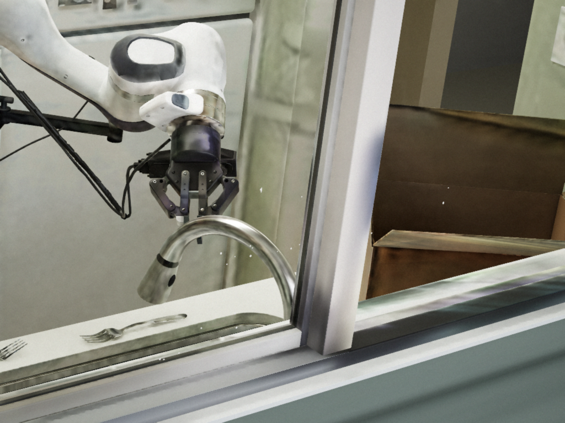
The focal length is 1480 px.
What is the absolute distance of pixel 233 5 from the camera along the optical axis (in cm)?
372.2

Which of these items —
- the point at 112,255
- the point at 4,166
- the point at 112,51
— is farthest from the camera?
the point at 112,255

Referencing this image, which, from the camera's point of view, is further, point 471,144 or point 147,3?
point 147,3

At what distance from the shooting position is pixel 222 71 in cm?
224.4

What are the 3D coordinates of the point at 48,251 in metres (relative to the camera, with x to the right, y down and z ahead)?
(-0.565, 0.098, 3.580)

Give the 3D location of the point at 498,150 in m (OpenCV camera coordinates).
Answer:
(0.402, -0.115, 2.762)

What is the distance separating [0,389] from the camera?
2.286 meters

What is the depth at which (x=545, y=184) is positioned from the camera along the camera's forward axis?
9.199 ft

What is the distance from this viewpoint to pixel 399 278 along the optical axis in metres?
2.516

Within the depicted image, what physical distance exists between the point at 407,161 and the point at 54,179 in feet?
3.538

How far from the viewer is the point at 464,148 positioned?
108.48 inches

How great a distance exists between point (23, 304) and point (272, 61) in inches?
34.78

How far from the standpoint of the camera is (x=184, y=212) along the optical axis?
7.036 feet

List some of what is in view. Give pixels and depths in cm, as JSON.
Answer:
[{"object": "steel fork", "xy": [113, 331], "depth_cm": 243.5}]

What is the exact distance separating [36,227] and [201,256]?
1.917 feet

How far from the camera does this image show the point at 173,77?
2208 millimetres

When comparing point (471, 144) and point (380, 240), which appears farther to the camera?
point (471, 144)

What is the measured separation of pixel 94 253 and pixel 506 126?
1323mm
